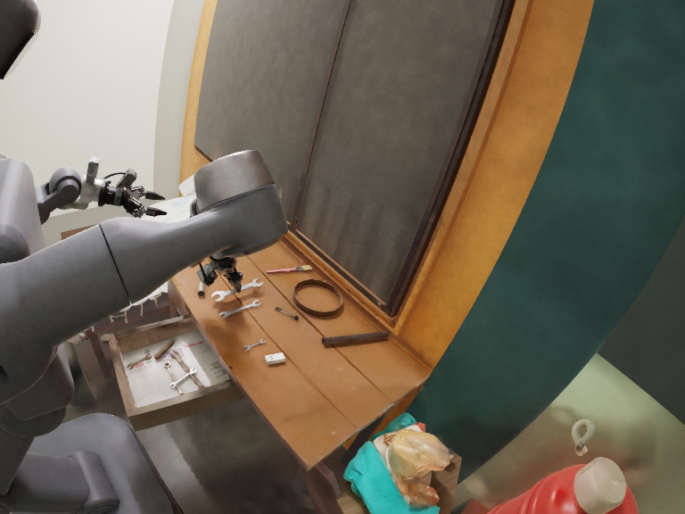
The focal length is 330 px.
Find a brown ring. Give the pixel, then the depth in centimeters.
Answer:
[300, 284], 107.2 centimeters

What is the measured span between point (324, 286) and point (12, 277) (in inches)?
37.61

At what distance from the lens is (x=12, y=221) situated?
239mm

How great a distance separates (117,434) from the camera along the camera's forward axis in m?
0.856

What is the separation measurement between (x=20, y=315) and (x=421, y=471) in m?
0.790

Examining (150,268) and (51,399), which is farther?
(51,399)

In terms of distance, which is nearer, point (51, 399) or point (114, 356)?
point (51, 399)

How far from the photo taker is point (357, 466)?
2.136 feet

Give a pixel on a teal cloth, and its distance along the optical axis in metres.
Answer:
(359, 470), 0.641 metres

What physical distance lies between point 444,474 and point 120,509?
963mm

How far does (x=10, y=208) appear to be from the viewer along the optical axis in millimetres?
250

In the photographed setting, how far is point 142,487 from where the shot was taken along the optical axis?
0.742m

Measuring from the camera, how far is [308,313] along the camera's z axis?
3.213 ft

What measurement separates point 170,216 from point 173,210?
0.212 ft

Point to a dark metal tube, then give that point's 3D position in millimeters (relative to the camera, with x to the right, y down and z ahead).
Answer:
[342, 339], at (1, 228, 905)

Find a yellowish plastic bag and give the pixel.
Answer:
(409, 447)

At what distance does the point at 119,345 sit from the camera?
0.766m

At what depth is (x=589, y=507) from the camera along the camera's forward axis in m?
0.349

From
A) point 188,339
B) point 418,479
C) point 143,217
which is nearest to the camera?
point 418,479

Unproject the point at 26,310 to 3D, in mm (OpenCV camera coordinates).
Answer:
(-264, 44, 188)

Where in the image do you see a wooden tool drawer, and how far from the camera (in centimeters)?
(154, 393), 73.0 centimeters

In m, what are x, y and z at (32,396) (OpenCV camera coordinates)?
(-0.493, 0.222, 0.335)
